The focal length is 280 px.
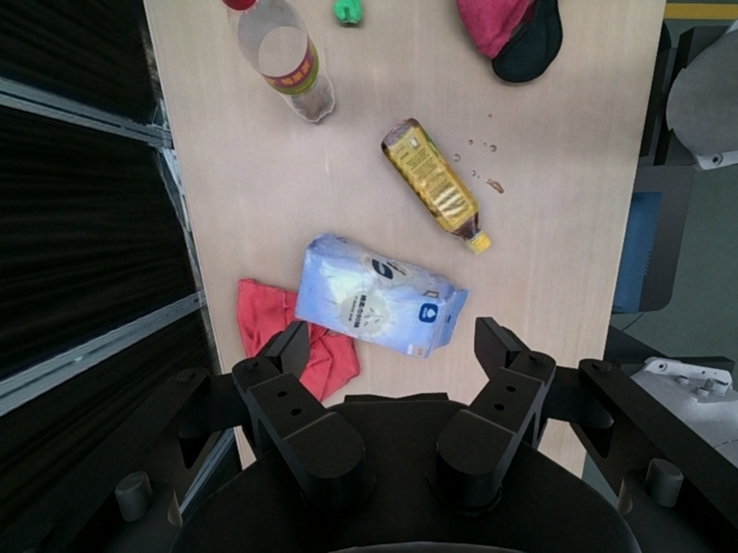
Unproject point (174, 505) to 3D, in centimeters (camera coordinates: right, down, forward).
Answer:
(-4.2, 5.0, 6.6)

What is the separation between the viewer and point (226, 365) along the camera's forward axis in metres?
0.54

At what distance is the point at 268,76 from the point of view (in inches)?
10.63

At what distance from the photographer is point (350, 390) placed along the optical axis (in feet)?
1.75

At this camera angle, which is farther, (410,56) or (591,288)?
(591,288)

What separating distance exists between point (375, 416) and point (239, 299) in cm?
45.7

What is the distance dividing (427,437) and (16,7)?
0.88 m

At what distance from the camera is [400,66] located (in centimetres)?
39.2

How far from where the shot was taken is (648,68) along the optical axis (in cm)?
36.8

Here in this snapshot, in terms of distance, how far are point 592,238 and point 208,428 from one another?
545mm

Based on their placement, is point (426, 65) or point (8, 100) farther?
point (8, 100)

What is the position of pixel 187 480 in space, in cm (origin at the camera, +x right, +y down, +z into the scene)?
(-5.0, 5.8, 8.5)

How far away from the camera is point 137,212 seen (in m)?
0.82

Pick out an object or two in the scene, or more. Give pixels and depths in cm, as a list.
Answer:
- blue tissue pack (348, 277): 39.3 cm
- clear drink bottle (262, 37): 22.7 cm

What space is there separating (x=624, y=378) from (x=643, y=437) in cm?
2.5

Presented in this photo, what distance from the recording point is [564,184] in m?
0.41

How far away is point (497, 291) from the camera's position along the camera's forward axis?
1.525 ft
